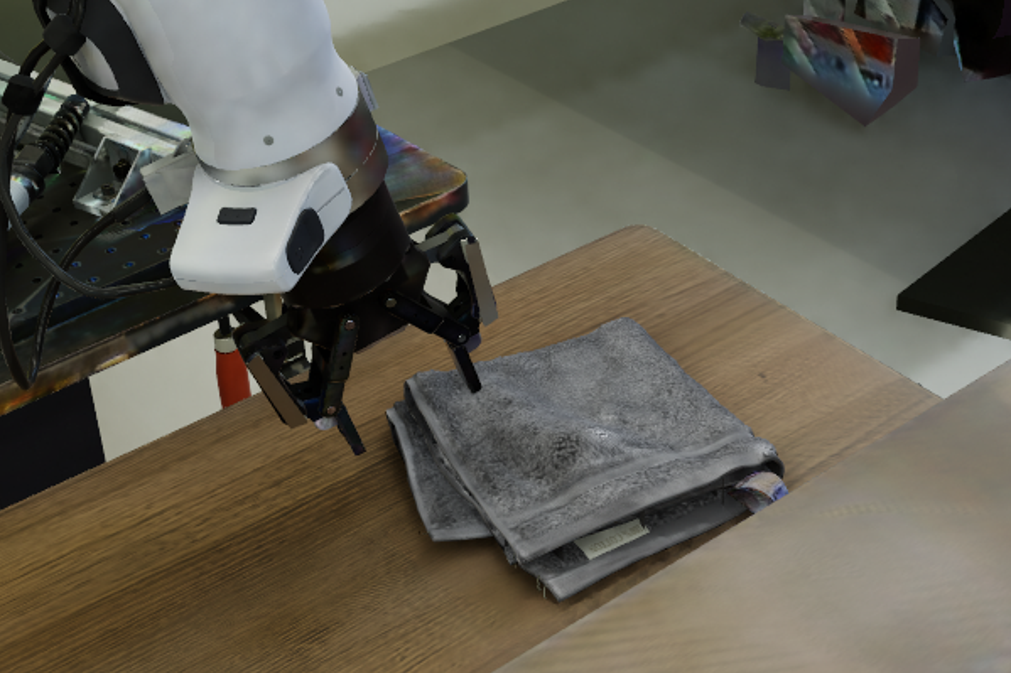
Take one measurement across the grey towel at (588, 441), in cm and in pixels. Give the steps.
Actual size ≈ 18.8 cm
Edge pixels: (422, 517), (705, 388)
Size in the image = sqrt((705 - 422)^2 + (517 - 388)^2) = 311 px
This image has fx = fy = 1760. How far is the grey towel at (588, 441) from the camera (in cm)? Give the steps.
Distance = focal length * actual size / size in the image = 1760 * 18.8 / 311 = 106.4 cm
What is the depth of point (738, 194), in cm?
273.9
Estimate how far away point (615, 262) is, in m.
1.242
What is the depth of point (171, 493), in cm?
102.3
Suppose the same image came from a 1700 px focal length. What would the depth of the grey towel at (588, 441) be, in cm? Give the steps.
Distance = focal length * actual size / size in the image = 1700 * 18.8 / 311 = 102.8 cm
